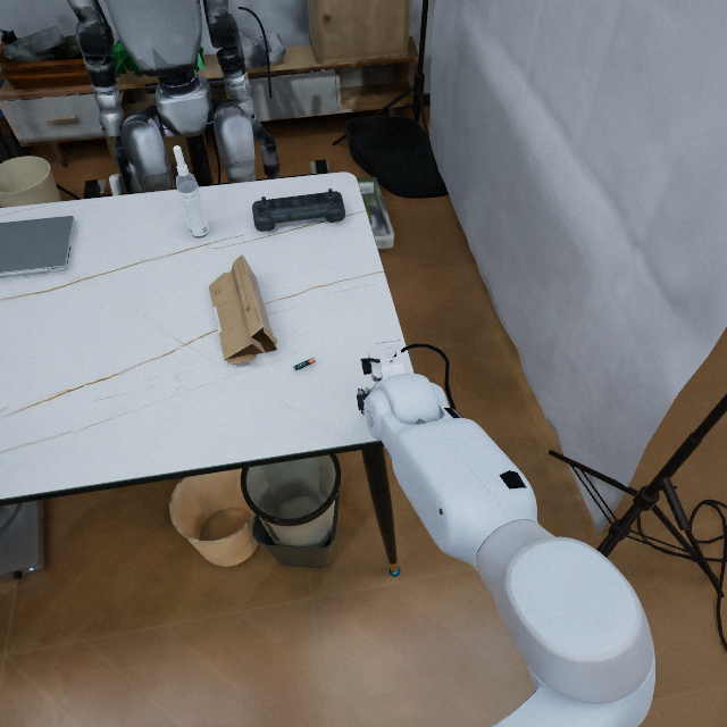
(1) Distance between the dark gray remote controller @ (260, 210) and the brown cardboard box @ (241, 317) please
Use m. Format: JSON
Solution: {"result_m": 0.33}
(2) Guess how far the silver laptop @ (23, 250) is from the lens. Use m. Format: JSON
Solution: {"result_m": 1.33}
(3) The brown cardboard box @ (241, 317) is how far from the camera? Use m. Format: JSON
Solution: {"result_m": 1.19}
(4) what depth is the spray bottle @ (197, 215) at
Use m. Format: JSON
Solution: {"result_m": 1.33}
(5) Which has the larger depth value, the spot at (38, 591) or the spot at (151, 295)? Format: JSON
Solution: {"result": "spot at (38, 591)"}
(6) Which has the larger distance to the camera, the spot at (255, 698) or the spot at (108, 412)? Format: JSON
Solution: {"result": "spot at (255, 698)"}
